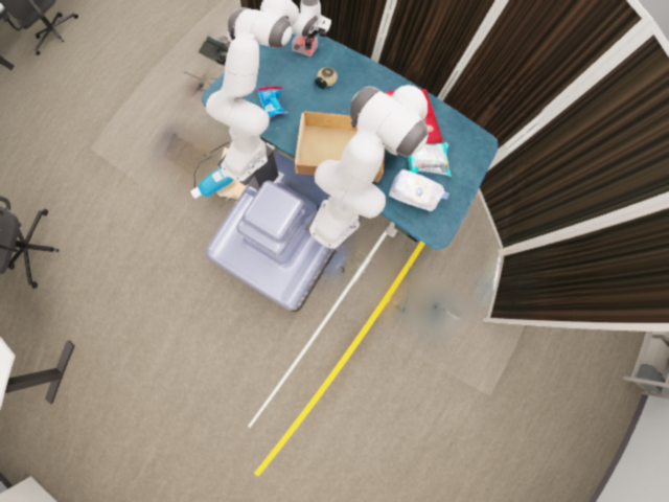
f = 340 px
**Question:** Can you measure the blue snack bag at pixel [270, 94] to the blue bottle at pixel [222, 180], in feet?
**Answer:** around 2.6 ft

**Question:** depth check: the blue bottle at pixel [222, 180] beyond the blue snack bag at pixel [270, 94]?
**Answer:** yes

**Question:** how far is it point [413, 118] to point [596, 278]
Measure in feet.
**Answer:** around 3.8 ft

**Question:** From where the camera stands, is point [596, 278] or point [527, 220] closer?
**Answer:** point [596, 278]

**Question:** Depth check: is point [617, 169] in front of point [413, 118] from the camera's point of view?
**Answer:** no

**Question:** whether point [401, 203] is farther from the viewer than point [206, 186]
**Answer:** no

**Question:** Could you estimate how far point [234, 154] is from the camera, in feet?
**Answer:** around 4.4 ft

